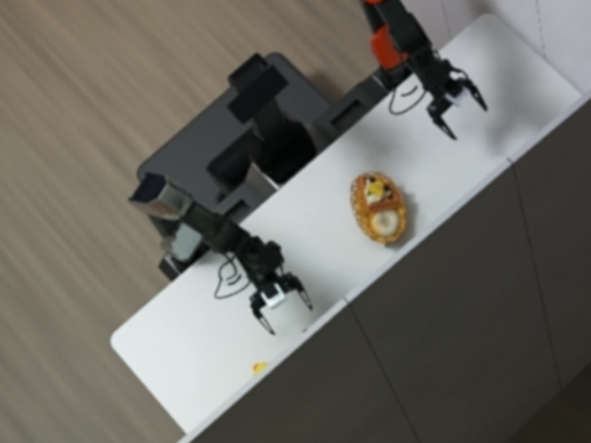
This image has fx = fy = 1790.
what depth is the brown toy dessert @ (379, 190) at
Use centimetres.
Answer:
406 centimetres.
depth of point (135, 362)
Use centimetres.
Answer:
412 centimetres.
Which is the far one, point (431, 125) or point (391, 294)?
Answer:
Point (431, 125).
